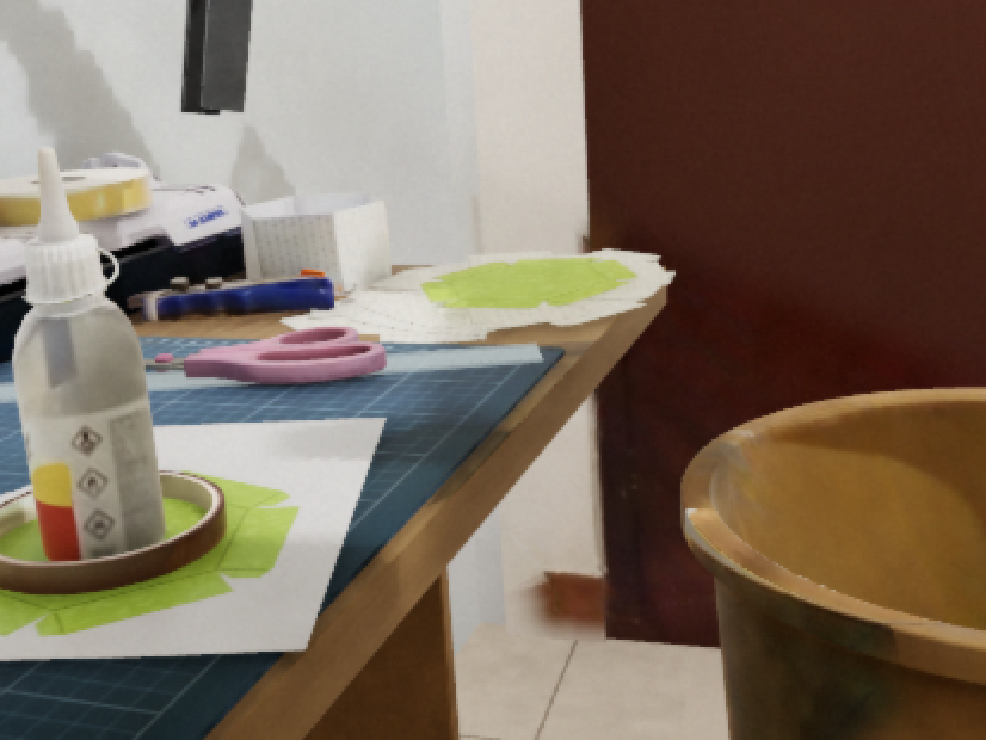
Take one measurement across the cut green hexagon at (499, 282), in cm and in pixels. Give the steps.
Real size ≈ 13.7 cm
Edges: (423, 282), (629, 282)
Size in the image = 629 - 423 = 206 px
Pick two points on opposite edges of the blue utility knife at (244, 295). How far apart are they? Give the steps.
Real size ≈ 13.1 cm
Edges: (126, 302), (333, 290)
Size in the image = √((333 - 126)² + (302 - 290)²) = 207 px
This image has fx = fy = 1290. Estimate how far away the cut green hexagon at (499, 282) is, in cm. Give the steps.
Depth = focal length · real size / size in the image = 1290 · 13.7 / 206 = 85.8 cm
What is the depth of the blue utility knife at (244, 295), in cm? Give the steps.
Depth = focal length · real size / size in the image = 1290 · 13.1 / 207 = 81.6 cm
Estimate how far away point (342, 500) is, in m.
0.48
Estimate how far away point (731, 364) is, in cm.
171.6
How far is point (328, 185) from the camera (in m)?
1.44
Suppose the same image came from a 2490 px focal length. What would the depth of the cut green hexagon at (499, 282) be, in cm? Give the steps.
Depth = focal length · real size / size in the image = 2490 · 13.7 / 206 = 165.6 cm
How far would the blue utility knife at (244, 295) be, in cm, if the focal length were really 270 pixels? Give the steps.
Depth = focal length · real size / size in the image = 270 · 13.1 / 207 = 17.1 cm
